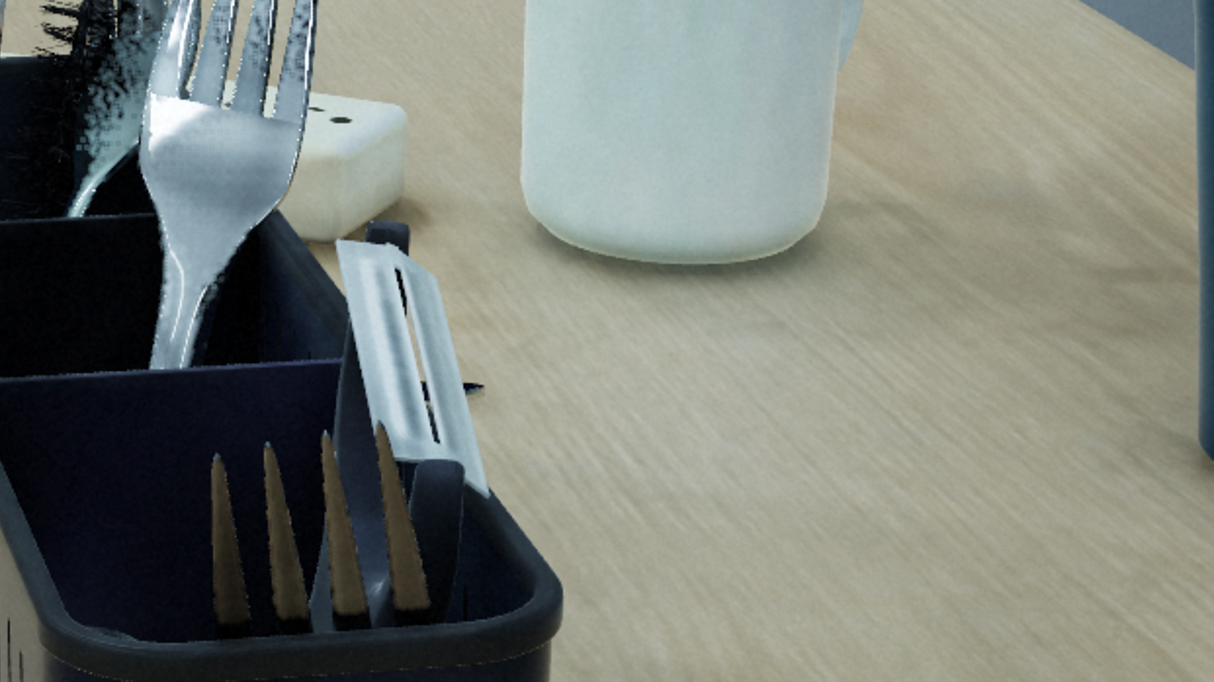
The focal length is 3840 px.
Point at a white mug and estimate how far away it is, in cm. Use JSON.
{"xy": [745, 40], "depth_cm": 90.9}
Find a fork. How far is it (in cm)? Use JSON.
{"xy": [216, 167], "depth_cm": 57.6}
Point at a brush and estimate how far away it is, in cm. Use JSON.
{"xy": [69, 104], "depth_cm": 65.8}
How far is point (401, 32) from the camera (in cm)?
114.2
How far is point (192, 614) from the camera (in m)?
0.521
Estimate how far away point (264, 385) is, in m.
0.513
